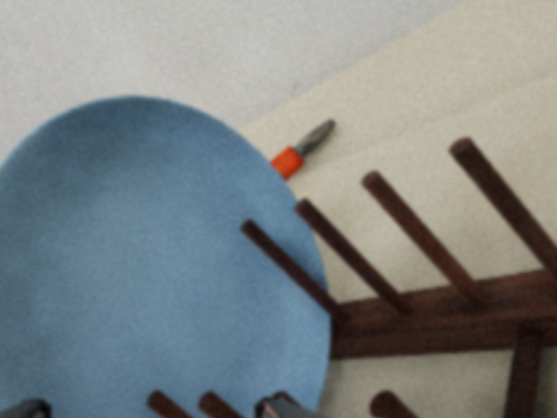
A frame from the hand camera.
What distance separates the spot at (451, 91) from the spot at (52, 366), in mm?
About 361mm.

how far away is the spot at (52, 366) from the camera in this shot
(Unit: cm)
About 22.6cm.

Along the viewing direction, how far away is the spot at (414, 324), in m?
About 0.277m.

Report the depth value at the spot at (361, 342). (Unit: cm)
About 30.1cm.

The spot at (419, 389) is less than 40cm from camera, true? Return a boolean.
True

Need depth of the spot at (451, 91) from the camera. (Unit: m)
About 0.462m.

